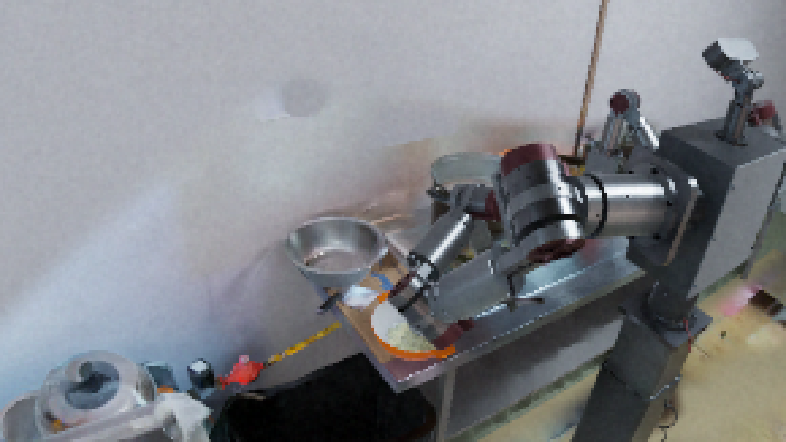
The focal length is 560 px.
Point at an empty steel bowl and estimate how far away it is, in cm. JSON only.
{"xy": [321, 248], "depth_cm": 157.4}
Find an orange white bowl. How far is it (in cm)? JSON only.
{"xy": [383, 318], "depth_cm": 133.0}
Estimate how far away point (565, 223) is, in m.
0.764
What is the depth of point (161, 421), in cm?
102.3
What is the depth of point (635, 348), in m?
1.193
